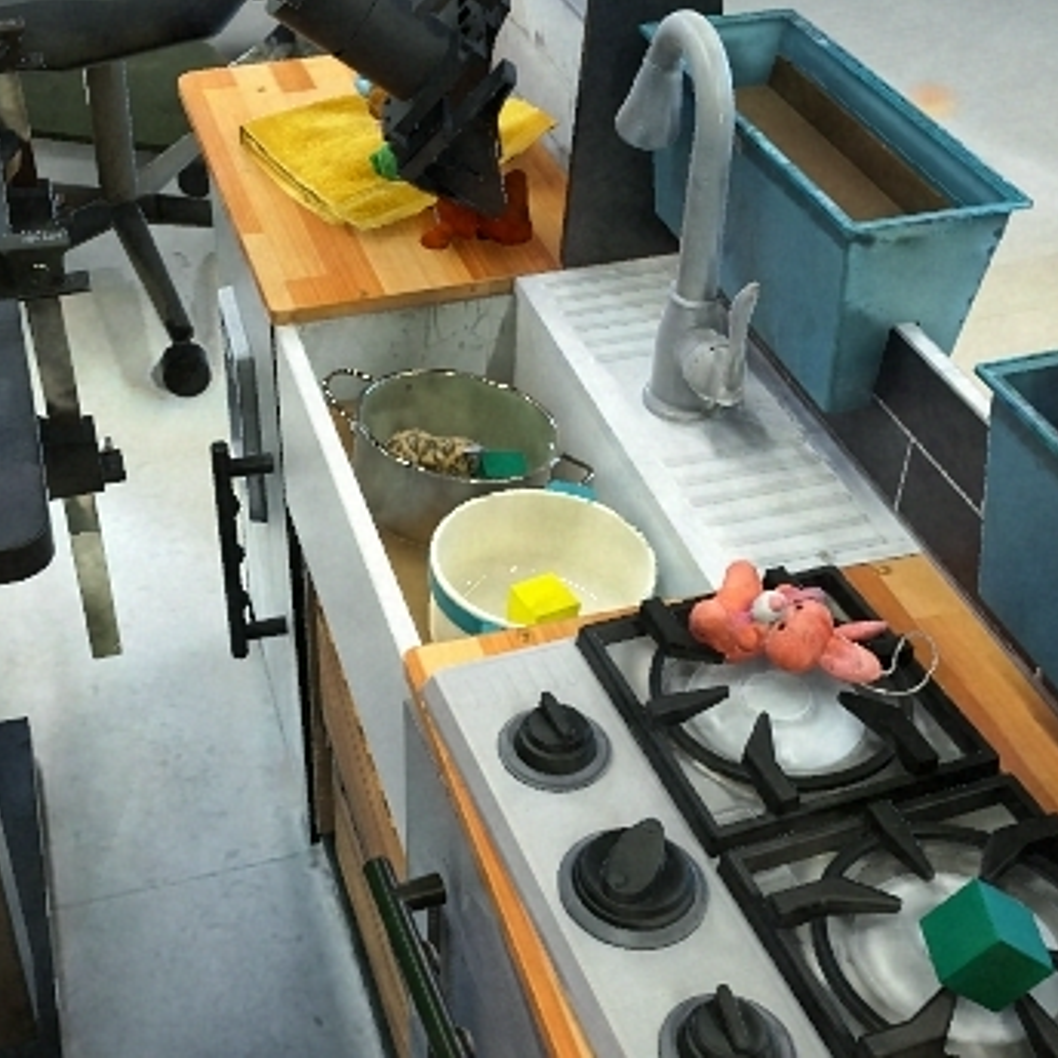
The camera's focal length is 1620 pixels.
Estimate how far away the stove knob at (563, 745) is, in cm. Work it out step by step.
Real size ≈ 3.5 cm
Opposite edges: (523, 718), (590, 763)
Apparent size = sqrt((590 - 523)^2 + (763 - 718)^2) = 81 px
Distance from the camera = focal length * real size / apparent size = 1620 * 3.5 / 81 = 70.0 cm
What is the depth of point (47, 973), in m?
1.268
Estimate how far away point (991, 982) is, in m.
0.582
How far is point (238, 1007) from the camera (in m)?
1.299
